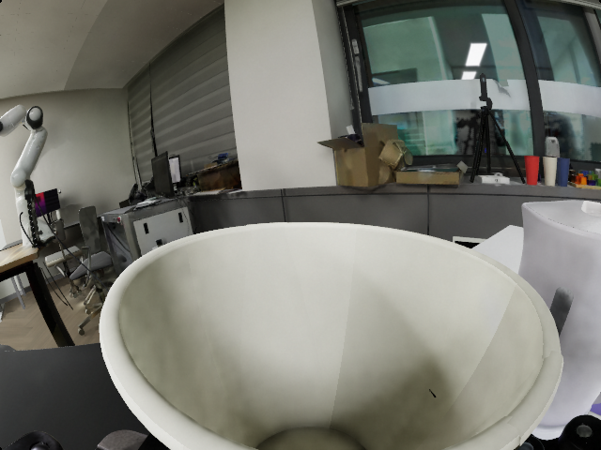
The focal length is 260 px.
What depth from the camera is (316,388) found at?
0.097 meters

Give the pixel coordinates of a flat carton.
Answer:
(451,178)

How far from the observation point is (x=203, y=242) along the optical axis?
0.232 ft

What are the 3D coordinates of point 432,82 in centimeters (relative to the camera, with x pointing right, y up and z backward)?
(88.7, 95.7, -139.2)

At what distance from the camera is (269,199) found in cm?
176.4

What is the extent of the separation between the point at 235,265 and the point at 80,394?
326mm

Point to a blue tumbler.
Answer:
[562, 178]

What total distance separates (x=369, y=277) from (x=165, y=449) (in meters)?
0.080

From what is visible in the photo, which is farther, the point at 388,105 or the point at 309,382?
the point at 388,105

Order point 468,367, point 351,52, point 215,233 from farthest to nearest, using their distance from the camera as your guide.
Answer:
point 351,52, point 215,233, point 468,367

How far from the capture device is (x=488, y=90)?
47.39 inches

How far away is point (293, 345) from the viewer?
94mm

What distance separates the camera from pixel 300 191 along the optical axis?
5.310 feet

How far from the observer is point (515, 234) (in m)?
0.531

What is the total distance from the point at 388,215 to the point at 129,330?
1433mm

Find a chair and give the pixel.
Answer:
[97, 266]

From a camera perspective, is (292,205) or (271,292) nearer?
(271,292)

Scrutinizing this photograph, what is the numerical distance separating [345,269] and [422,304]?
0.030 meters

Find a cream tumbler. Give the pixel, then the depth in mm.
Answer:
[547,165], 841 mm

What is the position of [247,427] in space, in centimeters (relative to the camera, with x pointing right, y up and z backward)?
(-2.2, -8.4, -8.2)

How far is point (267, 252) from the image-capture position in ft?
0.288

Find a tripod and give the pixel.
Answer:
(484,91)
